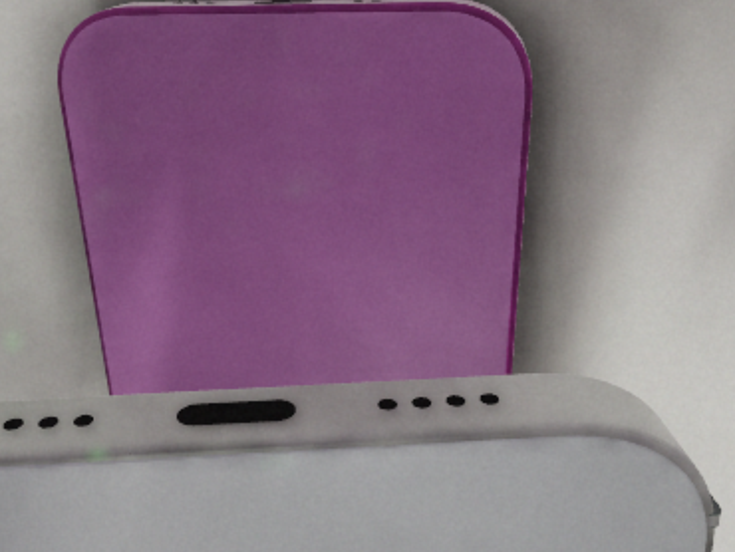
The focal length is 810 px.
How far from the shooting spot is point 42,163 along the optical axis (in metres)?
0.146

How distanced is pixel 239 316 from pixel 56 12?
60mm

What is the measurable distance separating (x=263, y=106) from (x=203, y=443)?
0.074 m

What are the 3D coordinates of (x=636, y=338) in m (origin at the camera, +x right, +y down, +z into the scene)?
(0.048, 0.011, 0.150)

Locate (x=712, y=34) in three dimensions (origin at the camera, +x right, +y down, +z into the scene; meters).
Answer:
(0.052, -0.037, 0.126)

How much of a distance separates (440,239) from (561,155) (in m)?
0.028

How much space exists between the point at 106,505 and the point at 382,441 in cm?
2.0

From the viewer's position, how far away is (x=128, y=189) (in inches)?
5.05

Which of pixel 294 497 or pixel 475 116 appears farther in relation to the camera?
pixel 475 116

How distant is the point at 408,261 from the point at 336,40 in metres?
0.035

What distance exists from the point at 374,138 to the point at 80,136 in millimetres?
46

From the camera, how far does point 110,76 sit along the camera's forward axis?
12.1 centimetres

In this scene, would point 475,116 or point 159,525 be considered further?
point 475,116

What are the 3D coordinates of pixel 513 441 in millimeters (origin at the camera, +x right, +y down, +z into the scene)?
(10, 12, 57)

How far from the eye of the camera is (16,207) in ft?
0.493

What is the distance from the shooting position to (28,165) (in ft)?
0.480

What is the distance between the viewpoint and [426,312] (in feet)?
0.429

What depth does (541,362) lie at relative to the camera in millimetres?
154

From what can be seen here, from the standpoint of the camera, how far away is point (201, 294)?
0.135 m

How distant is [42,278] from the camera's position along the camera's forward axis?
0.514 feet
